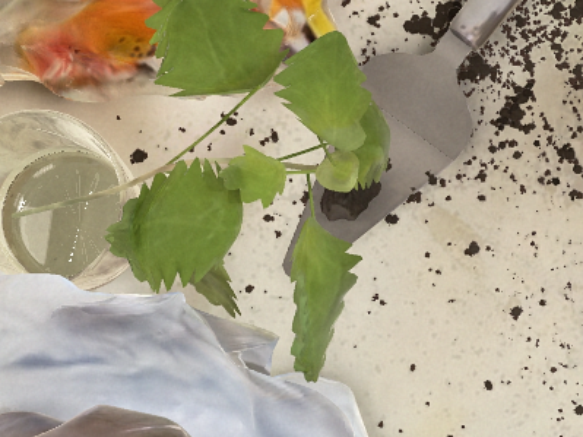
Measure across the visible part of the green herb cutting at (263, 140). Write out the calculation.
Physical span ≈ 10.4 cm
Edges: (181, 283), (325, 33)
Span in pixels = √((325 - 181)² + (283 - 33)²) = 289 px
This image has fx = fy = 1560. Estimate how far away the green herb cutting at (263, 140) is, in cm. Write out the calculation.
Depth = focal length · physical span / span in pixels = 1560 · 10.4 / 289 = 56.1 cm
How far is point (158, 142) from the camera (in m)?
0.750
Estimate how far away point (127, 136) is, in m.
0.750
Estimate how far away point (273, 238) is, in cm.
74.7
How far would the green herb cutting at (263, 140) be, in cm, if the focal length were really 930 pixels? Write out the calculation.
Depth = focal length · physical span / span in pixels = 930 · 10.4 / 289 = 33.5 cm
